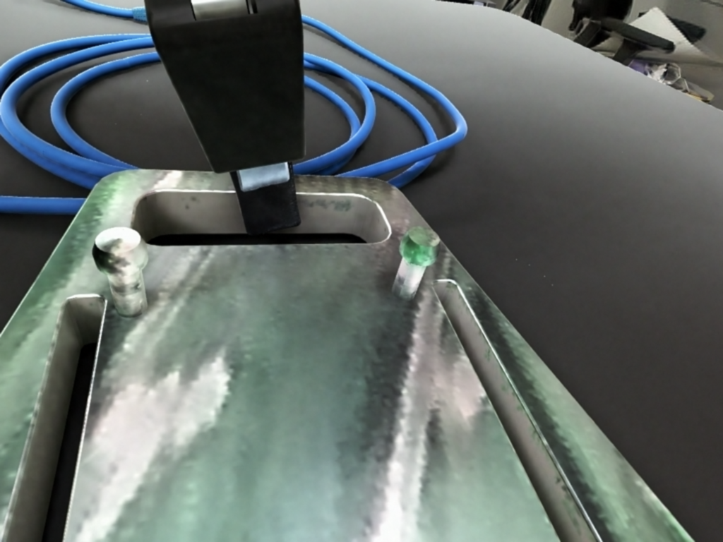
[INFO] the blue cable located at (x=35, y=149) z distance from camera: 0.19 metres
[INFO] the point at (x=604, y=311) vs the point at (x=656, y=106) nearer camera: The point at (x=604, y=311)
[INFO] farther of the point at (x=695, y=363) and the point at (x=275, y=452): The point at (x=695, y=363)
[INFO] lens-to-point at (x=438, y=411) distance: 0.12 metres
[INFO] range offset the point at (x=721, y=206) behind the point at (x=185, y=458): 0.22 metres
[INFO] 3D dist the blue cable located at (x=35, y=149) to the point at (x=438, y=411): 0.19 metres
[INFO] distance the point at (x=185, y=458) to the point at (x=656, y=106): 0.55 metres
[INFO] the point at (x=604, y=311) to the point at (x=721, y=206) straight line: 0.19 metres
